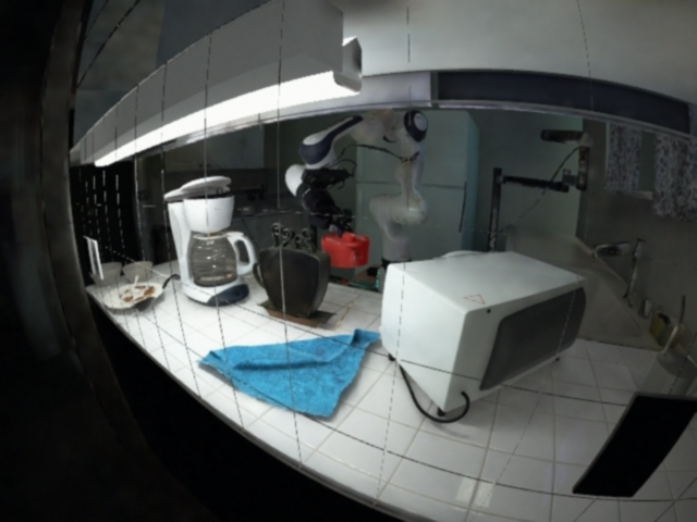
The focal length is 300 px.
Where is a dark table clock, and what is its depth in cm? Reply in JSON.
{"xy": [315, 262], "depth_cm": 66.8}
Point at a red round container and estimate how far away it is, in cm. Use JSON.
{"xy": [337, 245], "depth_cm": 72.1}
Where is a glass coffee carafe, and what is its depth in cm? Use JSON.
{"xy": [223, 257], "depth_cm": 80.6}
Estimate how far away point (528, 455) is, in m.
0.32
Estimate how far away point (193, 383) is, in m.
0.48
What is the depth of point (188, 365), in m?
0.53
